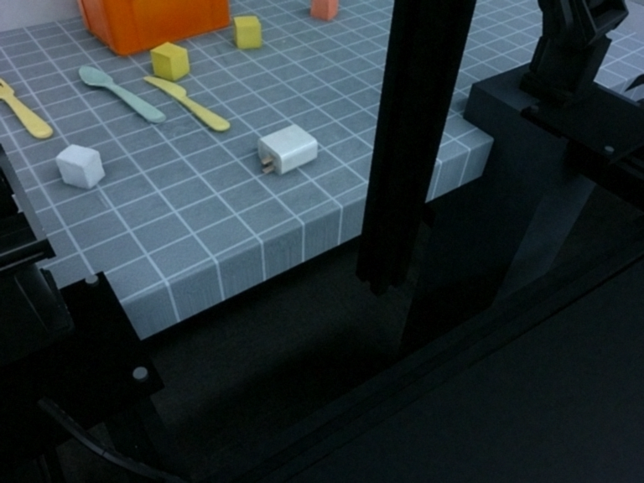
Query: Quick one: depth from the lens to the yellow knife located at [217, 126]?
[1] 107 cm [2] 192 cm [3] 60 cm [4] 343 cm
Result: 3
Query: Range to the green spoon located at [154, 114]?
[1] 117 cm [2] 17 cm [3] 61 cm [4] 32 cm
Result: 3
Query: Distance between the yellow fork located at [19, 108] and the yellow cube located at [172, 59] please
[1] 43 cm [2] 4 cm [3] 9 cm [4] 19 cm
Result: 4
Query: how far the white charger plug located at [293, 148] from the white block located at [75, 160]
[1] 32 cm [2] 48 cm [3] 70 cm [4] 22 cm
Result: 4
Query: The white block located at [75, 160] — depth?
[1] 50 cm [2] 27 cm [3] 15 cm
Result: 1
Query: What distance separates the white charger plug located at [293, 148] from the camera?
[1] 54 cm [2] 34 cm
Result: 1
